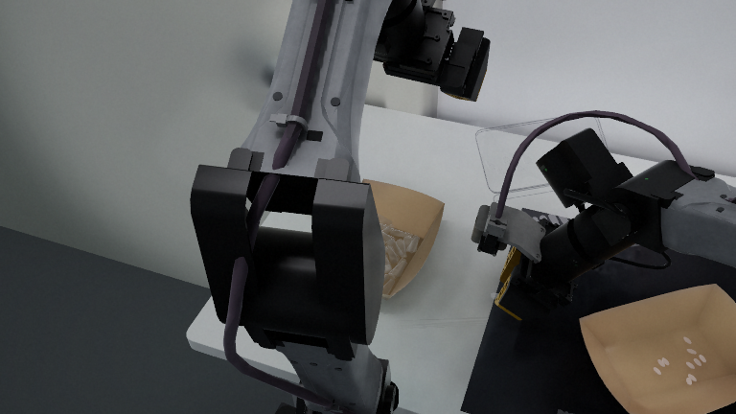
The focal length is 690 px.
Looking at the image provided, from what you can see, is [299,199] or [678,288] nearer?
[299,199]

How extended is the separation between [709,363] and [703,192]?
288 millimetres

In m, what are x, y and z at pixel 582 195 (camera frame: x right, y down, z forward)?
(0.208, -0.012, 0.673)

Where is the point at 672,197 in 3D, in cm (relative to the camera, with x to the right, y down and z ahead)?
(26.4, -0.8, 60.0)

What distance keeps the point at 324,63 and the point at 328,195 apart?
0.264 ft

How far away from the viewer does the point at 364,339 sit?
0.40 m

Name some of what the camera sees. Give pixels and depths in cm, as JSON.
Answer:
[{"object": "tan paper tray", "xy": [624, 354], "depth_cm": 80.3}, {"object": "open cardboard box", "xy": [407, 213], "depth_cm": 94.6}]

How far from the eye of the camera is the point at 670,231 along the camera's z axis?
2.005ft

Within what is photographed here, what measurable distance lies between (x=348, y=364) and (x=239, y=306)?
0.407 ft

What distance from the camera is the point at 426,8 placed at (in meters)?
0.60

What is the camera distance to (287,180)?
360 millimetres

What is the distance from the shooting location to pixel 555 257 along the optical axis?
2.464 ft

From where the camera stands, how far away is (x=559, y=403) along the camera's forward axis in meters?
0.77

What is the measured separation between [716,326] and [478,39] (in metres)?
0.47

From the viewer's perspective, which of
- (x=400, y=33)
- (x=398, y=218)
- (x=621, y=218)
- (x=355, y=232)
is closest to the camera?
(x=355, y=232)

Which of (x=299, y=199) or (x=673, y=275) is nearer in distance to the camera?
(x=299, y=199)

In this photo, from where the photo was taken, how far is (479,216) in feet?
2.58

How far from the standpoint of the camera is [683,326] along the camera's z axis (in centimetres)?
82.4
